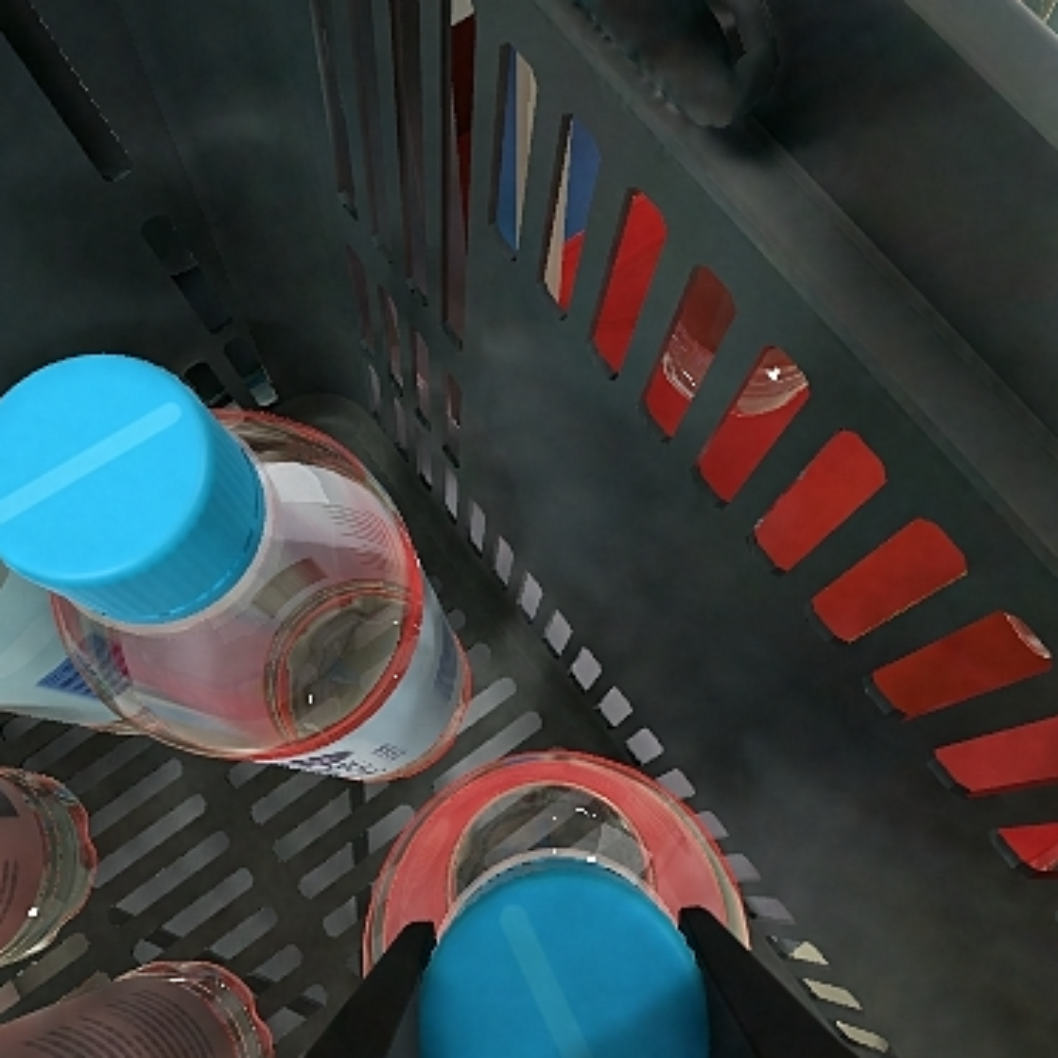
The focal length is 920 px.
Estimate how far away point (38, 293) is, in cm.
23.3
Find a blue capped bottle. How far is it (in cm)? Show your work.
Pixel: (341, 628)
Edge pixels: (176, 748), (394, 508)
Span in the image = sqrt((394 - 176)**2 + (748 - 508)**2) = 324 px
Physical span ~ 5.2 cm
Depth = focal length * physical span / span in the image = 920 * 5.2 / 324 = 14.8 cm
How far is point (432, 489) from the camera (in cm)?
30.8
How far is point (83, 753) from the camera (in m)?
0.31
